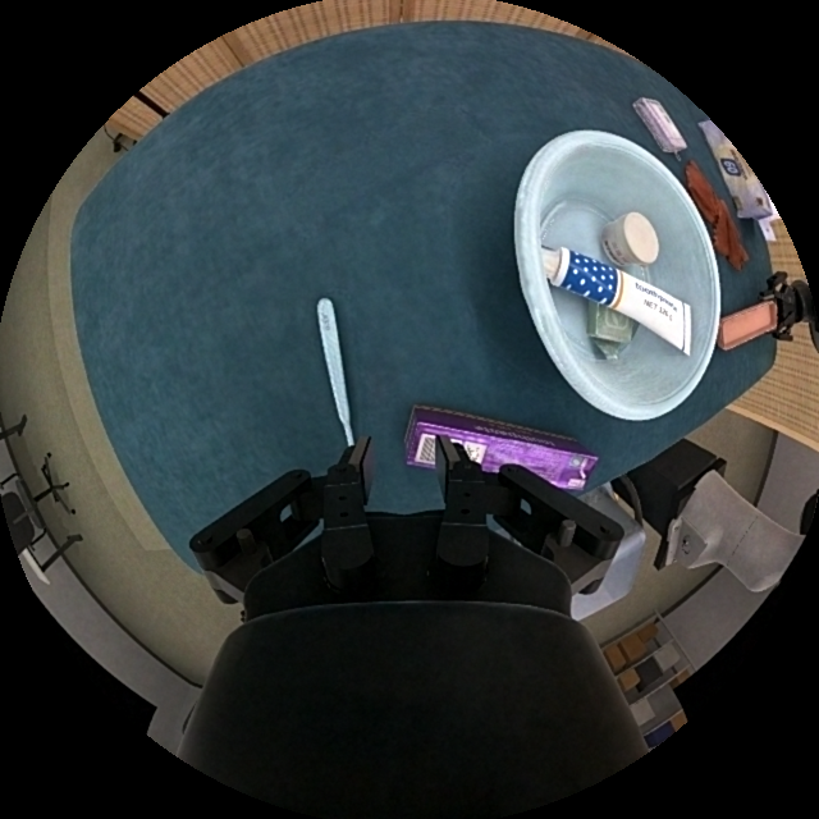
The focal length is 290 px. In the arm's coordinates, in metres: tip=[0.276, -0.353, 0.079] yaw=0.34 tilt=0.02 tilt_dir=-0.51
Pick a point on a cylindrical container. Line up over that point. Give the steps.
Cylindrical container: pixel (612, 247)
Where the gripper would land: (401, 400)
Gap right in the image ≈ 0.216 m
Gap up in the image ≈ 0.163 m
Image right, in the arm's axes = (cos(yaw), sin(yaw)) = (cos(0.34), sin(0.34)) = (0.943, 0.333)
Image up, in the arm's axes = (-sin(yaw), cos(yaw)) = (-0.333, 0.943)
Move = gap right × image right + gap up × image up = 0.216 × (0.943, 0.333) + 0.163 × (-0.333, 0.943) = (0.149, 0.226) m
Target = tip + move = (0.276, -0.353) + (0.149, 0.226) = (0.425, -0.127) m
Length of the move = √(0.149² + 0.226²) = 0.271 m
Lined up already (within 0.02 m)? 0.271 ≥ 0.02, so no
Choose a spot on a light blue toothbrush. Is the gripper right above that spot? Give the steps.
Light blue toothbrush: pixel (338, 387)
Where the gripper would land: (401, 400)
Gap right in the image ≈ -0.058 m
Gap up in the image ≈ 0.017 m
Image right, in the arm's axes = (cos(yaw), sin(yaw)) = (cos(0.34), sin(0.34)) = (0.943, 0.333)
Image up, in the arm's axes = (-sin(yaw), cos(yaw)) = (-0.333, 0.943)
Move = gap right × image right + gap up × image up = -0.058 × (0.943, 0.333) + 0.017 × (-0.333, 0.943) = (-0.060, -0.003) m
Target = tip + move = (0.276, -0.353) + (-0.060, -0.003) = (0.216, -0.356) m
Length of the move = √((-0.060)² + (-0.003)²) = 0.060 m
Lined up (within 0.02 m)? 0.060 ≥ 0.02, so no
